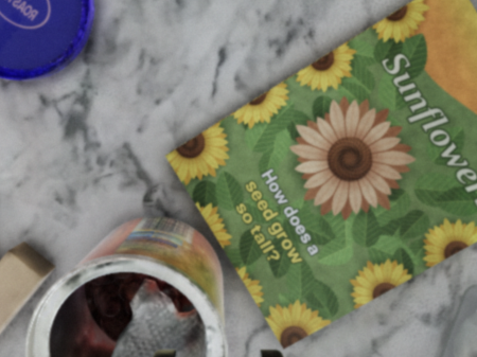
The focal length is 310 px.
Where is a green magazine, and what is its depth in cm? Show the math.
Position in the image: (315, 161)
Edges: (309, 64), (432, 265)
Apparent size = sqrt((432 - 309)^2 + (265 - 64)^2) = 236 px
Actual size: about 12.9 cm
Distance = focal length * actual size / apparent size = 310 * 12.9 / 236 = 16.9 cm
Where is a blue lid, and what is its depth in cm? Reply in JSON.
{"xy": [3, 4], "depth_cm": 17.8}
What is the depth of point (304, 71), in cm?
17.4
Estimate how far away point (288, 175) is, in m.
0.177
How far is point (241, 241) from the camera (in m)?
0.178
